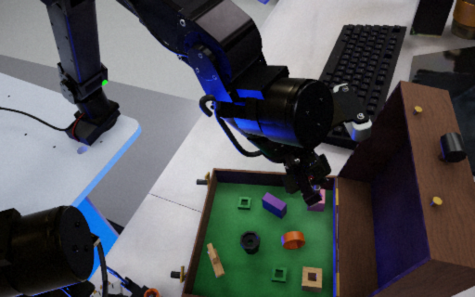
### I need the width of the dark grey octagonal socket at [245, 236].
~1.1 in

### Could you estimate how far the dark grey octagonal socket at [245, 236] is from the camera?
~21.1 in

### depth from camera for the purple rectangular block at [278, 204]
~21.9 in

